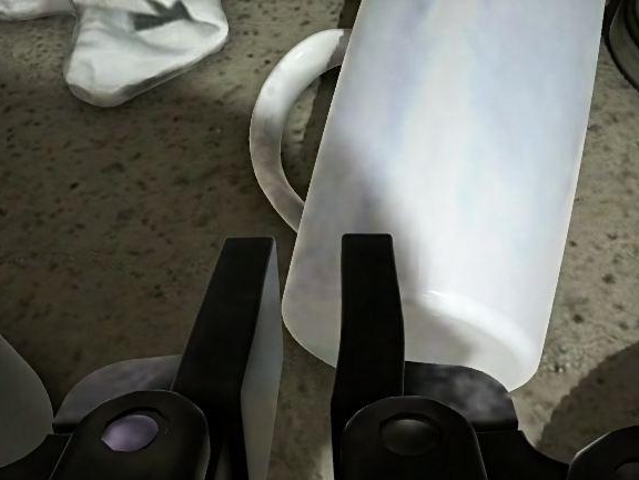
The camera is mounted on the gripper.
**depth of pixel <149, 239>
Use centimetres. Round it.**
It's 27 cm away.

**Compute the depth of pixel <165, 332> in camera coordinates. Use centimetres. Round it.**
Its depth is about 25 cm.

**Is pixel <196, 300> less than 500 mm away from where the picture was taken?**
Yes.

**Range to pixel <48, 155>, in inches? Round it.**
Around 11 in.

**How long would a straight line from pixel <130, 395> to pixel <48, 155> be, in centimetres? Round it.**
They're about 24 cm apart.

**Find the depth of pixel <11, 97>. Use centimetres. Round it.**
Maybe 31 cm.

